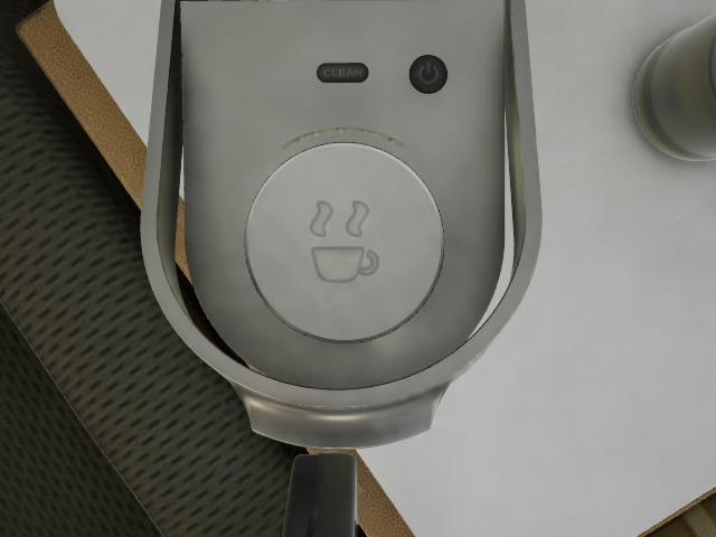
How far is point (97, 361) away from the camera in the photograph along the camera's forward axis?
591mm

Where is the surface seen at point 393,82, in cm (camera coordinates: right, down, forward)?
(1.1, -5.7, 22.0)

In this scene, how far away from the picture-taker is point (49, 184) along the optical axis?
59.2 cm

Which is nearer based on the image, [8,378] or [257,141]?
[257,141]

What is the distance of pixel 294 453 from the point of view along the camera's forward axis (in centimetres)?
82.3

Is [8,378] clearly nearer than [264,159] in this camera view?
No

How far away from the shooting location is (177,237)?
57.1 centimetres

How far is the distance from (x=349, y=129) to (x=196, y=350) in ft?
0.269

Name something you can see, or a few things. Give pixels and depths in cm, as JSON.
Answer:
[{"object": "gray coffee maker", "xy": [320, 178], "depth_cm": 22.1}]

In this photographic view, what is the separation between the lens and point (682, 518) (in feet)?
1.994

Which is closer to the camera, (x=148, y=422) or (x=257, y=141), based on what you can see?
(x=257, y=141)

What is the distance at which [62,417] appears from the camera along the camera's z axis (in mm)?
784

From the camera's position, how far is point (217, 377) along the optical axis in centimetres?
60.8

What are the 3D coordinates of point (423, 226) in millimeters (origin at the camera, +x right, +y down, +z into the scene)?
(20, -13, 221)

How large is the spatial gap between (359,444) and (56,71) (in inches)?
19.00

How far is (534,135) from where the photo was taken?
20.6 cm

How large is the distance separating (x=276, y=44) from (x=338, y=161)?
0.041 metres

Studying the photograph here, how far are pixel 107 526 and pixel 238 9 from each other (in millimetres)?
710
